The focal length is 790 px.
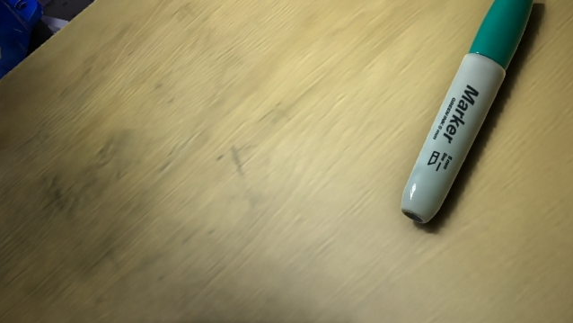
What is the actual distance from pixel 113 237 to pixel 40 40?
37.6 centimetres

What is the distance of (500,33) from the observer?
1.272 feet

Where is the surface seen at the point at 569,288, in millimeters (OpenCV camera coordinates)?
(118, 53, 330)

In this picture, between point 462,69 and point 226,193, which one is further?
point 226,193

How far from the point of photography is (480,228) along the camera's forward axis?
0.359 metres

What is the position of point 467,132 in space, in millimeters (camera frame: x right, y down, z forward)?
(85, -13, 373)

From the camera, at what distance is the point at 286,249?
0.393m

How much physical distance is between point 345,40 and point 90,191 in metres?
0.173

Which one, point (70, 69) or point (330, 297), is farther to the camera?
point (70, 69)

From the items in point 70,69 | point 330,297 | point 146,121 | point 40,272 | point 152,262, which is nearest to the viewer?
point 330,297

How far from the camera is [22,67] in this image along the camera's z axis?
556 mm

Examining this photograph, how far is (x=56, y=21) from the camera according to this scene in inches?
30.90

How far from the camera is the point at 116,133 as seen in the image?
19.07 inches

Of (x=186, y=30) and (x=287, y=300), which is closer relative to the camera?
(x=287, y=300)

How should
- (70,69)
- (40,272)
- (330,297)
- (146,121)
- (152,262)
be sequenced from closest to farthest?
(330,297) < (152,262) < (40,272) < (146,121) < (70,69)

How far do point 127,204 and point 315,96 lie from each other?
12.2cm

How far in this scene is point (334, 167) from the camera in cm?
40.8

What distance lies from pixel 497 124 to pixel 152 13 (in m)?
0.255

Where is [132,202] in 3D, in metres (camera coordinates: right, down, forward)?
(-0.087, 0.023, 0.450)

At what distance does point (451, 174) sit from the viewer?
0.367 metres

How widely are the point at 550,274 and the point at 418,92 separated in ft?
0.398

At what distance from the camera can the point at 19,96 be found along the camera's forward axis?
54.1 cm

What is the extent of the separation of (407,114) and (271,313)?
0.122 meters
